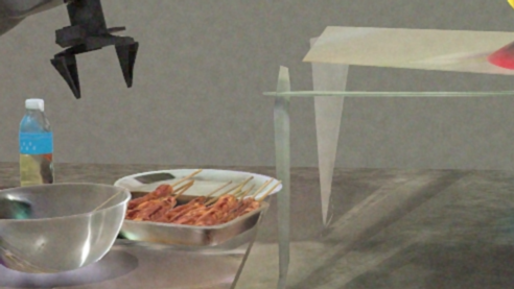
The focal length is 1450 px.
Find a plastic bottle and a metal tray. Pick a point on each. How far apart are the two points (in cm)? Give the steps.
Plastic bottle: pixel (40, 127), depth ≈ 253.2 cm
Metal tray: pixel (189, 238), depth ≈ 225.0 cm
Gap in the image plane ≈ 34.8 cm
Depth gap = 253.2 - 225.0 = 28.2 cm
Distance = √(gap in the image plane² + depth gap²) = √(34.8² + 28.2²) = 44.8 cm
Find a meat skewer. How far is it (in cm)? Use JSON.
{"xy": [173, 212], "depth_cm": 237.3}
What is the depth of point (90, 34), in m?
2.397
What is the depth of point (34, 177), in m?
2.548
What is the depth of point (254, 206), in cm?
237.7
